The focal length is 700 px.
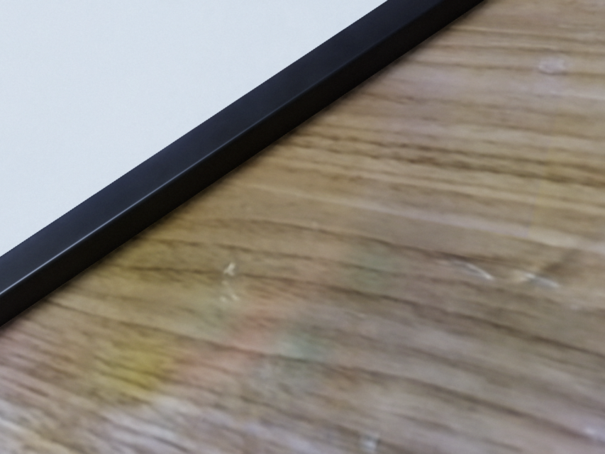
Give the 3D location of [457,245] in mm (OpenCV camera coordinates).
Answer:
(41, 5, 184)

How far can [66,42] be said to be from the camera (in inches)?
9.95

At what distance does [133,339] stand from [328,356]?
0.183 ft

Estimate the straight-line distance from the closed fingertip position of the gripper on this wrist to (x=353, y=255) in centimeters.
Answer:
11.2

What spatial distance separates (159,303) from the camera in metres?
0.197

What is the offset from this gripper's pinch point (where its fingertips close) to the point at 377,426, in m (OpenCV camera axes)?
(0.018, 0.045, 0.085)

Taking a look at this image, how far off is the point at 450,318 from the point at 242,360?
0.177 ft

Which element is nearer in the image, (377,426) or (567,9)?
(377,426)

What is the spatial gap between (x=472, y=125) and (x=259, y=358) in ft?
0.295

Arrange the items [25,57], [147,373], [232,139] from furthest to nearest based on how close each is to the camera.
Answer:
[25,57]
[232,139]
[147,373]

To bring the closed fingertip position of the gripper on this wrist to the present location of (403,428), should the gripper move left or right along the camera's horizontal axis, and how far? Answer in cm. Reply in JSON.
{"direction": "right", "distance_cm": 2.4}

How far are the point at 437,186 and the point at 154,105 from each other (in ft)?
0.307

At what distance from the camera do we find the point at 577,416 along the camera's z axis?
6.08 inches

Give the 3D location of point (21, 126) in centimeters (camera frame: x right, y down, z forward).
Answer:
(-9.4, -3.4, 23.5)

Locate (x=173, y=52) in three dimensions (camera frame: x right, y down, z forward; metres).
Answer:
(-0.043, -0.059, 0.235)

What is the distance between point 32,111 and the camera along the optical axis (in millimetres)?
237

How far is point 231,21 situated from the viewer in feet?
0.774

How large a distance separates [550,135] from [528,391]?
74 mm

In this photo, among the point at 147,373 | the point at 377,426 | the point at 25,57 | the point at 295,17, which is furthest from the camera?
the point at 25,57

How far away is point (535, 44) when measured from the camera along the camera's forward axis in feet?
0.698

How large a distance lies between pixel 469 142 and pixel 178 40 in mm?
105

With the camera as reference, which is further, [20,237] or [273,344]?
[20,237]

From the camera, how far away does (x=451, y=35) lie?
223 mm

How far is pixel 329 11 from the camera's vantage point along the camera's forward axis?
22.7cm

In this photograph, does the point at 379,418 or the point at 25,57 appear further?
the point at 25,57

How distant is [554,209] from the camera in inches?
7.17

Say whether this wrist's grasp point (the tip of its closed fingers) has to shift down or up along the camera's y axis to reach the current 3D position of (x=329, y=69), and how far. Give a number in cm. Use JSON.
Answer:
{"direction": "up", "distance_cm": 5.0}
